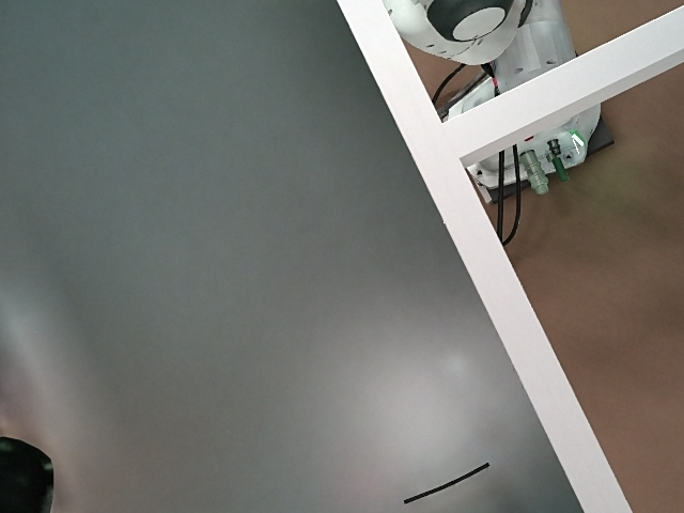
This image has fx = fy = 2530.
Point [511, 479] lies at roughly 433 centimeters from the camera.
Point [17, 470] lies at roughly 438 centimeters from the camera.
Point [638, 119] lies at roughly 368 centimeters from the camera.
